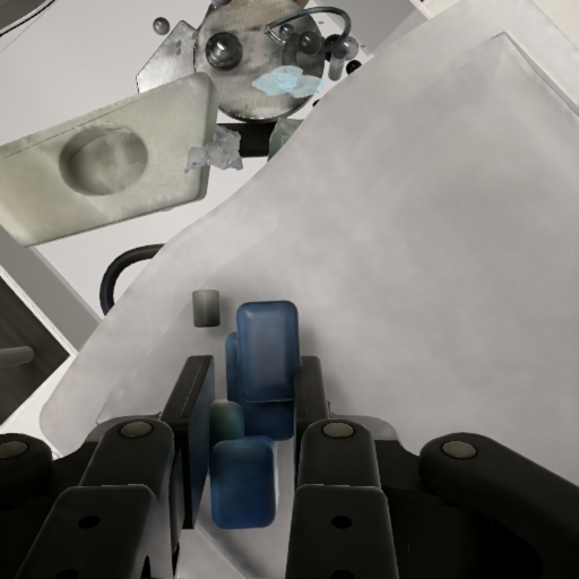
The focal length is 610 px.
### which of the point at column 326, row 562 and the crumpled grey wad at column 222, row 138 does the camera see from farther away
crumpled grey wad at column 222, row 138

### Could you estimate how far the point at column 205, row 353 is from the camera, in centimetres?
16.2

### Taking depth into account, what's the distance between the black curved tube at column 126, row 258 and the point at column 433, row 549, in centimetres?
15.1

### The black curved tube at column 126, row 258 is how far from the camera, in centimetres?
21.1

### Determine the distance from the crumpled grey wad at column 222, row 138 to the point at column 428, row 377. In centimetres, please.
9.7

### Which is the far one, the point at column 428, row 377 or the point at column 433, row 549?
point at column 428, row 377

